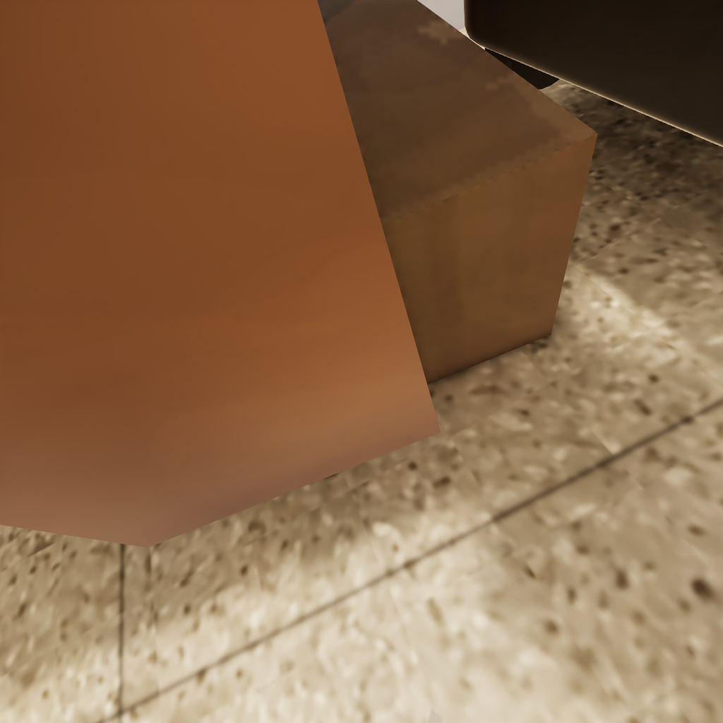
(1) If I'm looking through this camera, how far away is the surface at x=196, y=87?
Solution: Approximately 11.3 centimeters
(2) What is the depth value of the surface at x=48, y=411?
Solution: Approximately 20.2 centimeters
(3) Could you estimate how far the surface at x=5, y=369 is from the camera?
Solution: Approximately 17.3 centimeters
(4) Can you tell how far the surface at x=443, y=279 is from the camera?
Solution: Approximately 28.6 centimeters
